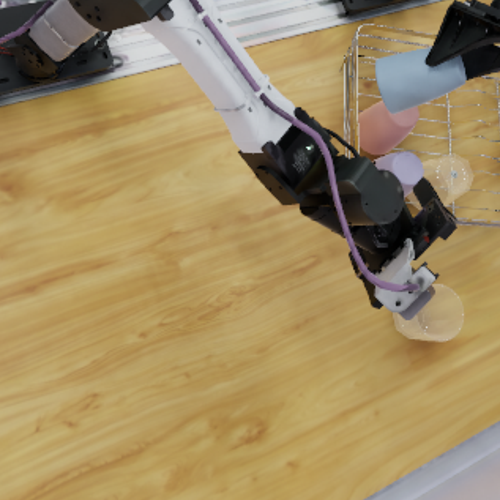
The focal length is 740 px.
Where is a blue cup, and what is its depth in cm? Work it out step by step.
Position in the image: (407, 79)
Edges: (378, 88), (463, 67)
Apparent span = √((463 − 378)² + (88 − 67)²) = 88 px
True span ≈ 11.6 cm
Depth = focal length × true span / apparent span = 740 × 11.6 / 88 = 97.5 cm
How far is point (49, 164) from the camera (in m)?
1.042
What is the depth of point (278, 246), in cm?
113.0
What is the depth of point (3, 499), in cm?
90.9
